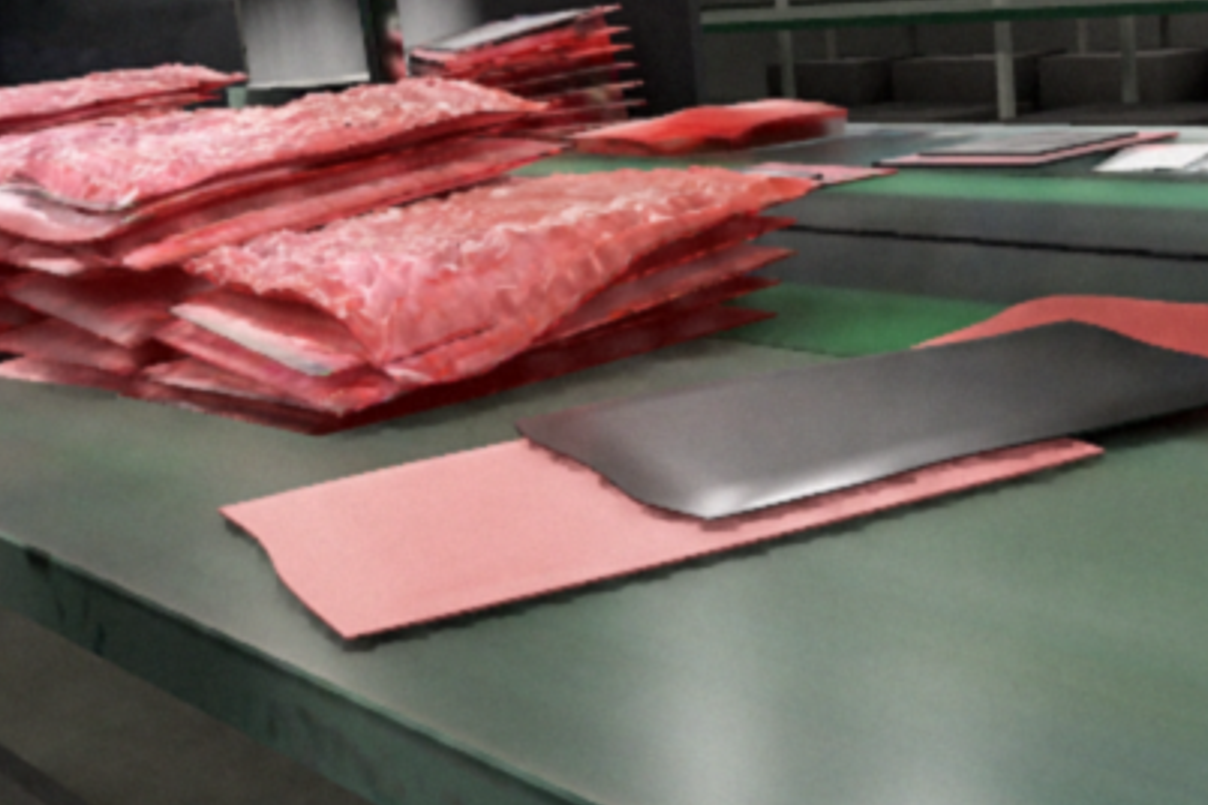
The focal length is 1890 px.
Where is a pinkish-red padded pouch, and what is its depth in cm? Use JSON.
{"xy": [377, 127], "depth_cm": 110.3}
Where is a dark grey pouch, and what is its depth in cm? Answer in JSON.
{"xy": [899, 428], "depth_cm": 74.2}
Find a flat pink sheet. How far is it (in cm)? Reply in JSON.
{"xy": [398, 539], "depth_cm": 66.6}
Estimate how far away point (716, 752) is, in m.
0.479
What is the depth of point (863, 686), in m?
0.515
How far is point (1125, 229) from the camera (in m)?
1.340
